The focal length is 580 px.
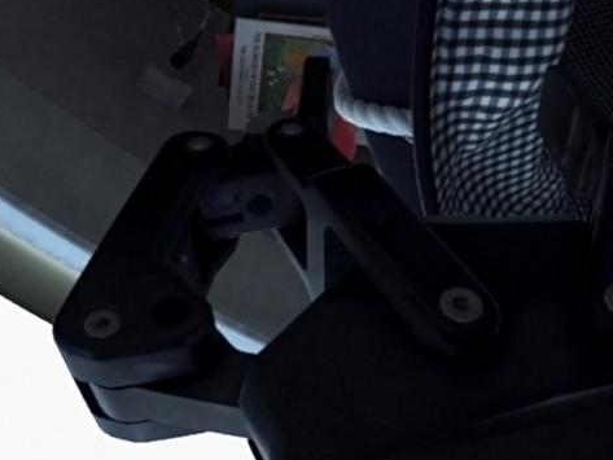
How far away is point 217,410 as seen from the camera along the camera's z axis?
80 millimetres

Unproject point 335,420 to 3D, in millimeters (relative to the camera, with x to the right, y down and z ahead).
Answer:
(3, 24, 71)

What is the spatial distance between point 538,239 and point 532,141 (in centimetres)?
18.3

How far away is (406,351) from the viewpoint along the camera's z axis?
0.078 m

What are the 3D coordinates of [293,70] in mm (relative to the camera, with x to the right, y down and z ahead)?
(-15, -172, 613)

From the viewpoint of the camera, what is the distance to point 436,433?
0.068 metres

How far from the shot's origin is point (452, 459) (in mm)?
44

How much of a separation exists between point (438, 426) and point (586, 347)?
2.5cm

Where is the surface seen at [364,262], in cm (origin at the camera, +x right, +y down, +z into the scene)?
(0.9, 0.5, 8.7)

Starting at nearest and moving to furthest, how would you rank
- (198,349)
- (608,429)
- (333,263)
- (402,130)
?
(608,429) → (198,349) → (333,263) → (402,130)

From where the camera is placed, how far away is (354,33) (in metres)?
0.262

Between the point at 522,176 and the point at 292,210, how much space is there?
19.0cm

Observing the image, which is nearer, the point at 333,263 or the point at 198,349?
the point at 198,349

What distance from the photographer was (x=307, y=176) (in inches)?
4.13

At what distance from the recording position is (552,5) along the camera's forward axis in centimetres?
18.6

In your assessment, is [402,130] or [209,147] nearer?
[209,147]

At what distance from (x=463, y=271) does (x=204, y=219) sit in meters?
0.058

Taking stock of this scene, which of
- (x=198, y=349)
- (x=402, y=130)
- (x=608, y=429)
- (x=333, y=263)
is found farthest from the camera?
(x=402, y=130)

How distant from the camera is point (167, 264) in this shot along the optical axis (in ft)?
0.289

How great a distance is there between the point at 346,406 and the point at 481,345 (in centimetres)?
1.9

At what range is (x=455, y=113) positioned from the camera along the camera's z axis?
21.6 cm

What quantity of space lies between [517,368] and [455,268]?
1.7 cm
